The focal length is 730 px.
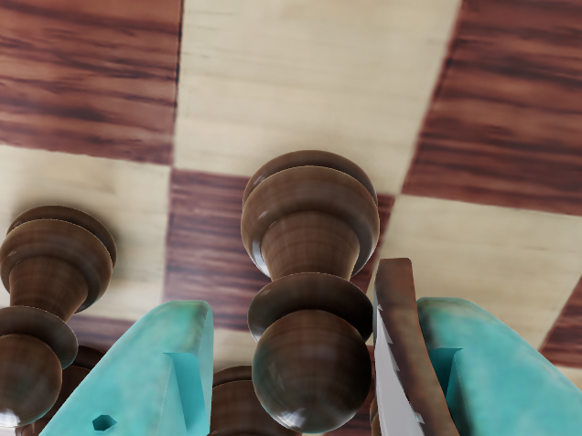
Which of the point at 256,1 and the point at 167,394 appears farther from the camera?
the point at 256,1

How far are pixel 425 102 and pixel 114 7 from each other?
0.039 metres

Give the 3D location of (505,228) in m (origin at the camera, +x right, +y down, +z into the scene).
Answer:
(0.030, 0.002, 0.103)

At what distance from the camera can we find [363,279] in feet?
0.358

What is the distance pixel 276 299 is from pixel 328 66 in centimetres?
3.3

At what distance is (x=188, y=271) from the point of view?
108mm

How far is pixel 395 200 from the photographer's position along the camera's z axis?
0.099m

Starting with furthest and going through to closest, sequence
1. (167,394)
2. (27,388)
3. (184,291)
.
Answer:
1. (184,291)
2. (27,388)
3. (167,394)

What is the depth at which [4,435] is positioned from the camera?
0.441 ft

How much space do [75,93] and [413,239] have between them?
0.050 meters

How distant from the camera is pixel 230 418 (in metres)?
0.114

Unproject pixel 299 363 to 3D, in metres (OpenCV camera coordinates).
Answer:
(0.001, 0.012, 0.060)

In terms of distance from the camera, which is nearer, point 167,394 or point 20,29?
point 167,394

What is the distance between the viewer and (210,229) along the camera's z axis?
0.103 m

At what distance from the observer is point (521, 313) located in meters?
0.114

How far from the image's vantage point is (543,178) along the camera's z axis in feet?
0.319

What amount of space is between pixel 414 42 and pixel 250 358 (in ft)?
0.198

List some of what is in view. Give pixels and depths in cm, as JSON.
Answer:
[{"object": "dark brown pawn", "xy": [317, 338], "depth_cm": 6.1}]
